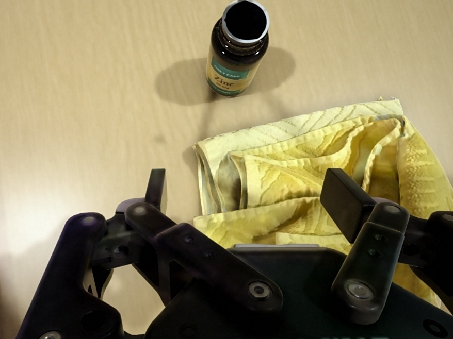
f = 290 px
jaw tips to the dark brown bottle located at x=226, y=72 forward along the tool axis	0.11 m
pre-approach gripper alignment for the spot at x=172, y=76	left by 0.05 m, up by 0.03 m
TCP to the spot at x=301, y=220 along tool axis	0.05 m
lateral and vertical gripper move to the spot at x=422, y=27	right by 0.22 m, up by 0.07 m
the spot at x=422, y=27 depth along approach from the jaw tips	0.20 m
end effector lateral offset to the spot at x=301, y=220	right by 0.07 m
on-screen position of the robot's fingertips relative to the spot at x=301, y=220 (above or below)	above
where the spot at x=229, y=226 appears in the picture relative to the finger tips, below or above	below
